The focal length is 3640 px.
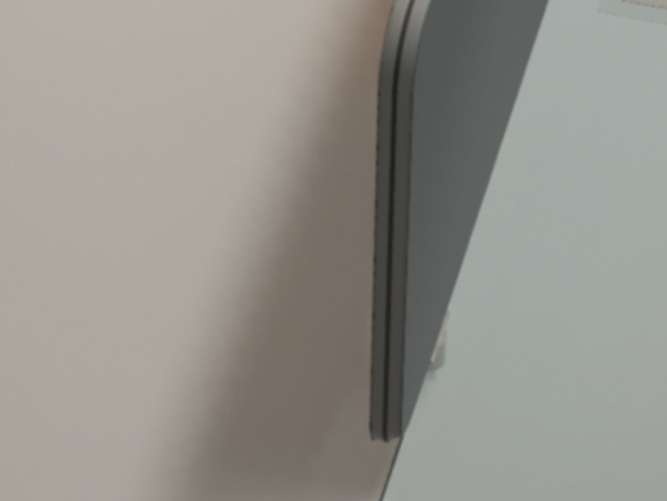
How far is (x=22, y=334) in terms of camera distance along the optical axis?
2.07 m

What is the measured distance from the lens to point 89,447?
201.6cm

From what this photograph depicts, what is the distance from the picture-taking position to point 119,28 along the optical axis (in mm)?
2242

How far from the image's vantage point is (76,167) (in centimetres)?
216.1

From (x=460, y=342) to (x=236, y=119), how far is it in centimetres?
22.0

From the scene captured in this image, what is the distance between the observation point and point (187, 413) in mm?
2033

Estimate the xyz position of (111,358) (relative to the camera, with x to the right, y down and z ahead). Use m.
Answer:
(-0.126, 0.061, 2.060)

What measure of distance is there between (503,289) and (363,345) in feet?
0.30

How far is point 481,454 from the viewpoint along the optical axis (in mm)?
2014

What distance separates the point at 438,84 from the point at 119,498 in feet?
1.03

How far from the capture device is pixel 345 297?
209.3 centimetres

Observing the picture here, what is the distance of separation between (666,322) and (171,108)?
0.33 meters

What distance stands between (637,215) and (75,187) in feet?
1.09

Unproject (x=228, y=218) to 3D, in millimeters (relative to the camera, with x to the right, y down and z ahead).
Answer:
(-61, -19, 2134)

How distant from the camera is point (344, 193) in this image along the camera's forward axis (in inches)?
84.57

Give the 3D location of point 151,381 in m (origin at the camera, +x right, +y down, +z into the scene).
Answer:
(-0.102, 0.074, 2.049)

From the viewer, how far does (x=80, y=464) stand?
2.01 meters
